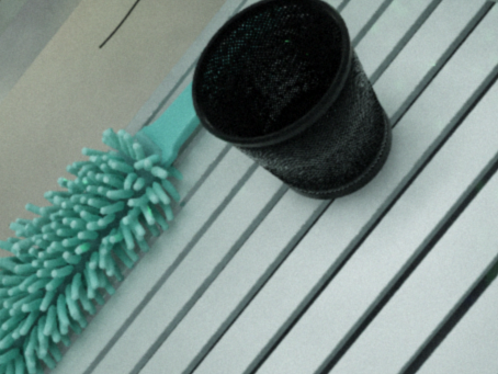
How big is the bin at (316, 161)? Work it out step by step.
Real size ≈ 12.2 cm
Edge pixels: (243, 9), (330, 199)
Size in the image = √((330 - 243)² + (199 - 9)²) = 209 px
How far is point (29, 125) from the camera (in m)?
1.893
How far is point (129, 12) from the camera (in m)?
1.818
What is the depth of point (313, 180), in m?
0.265
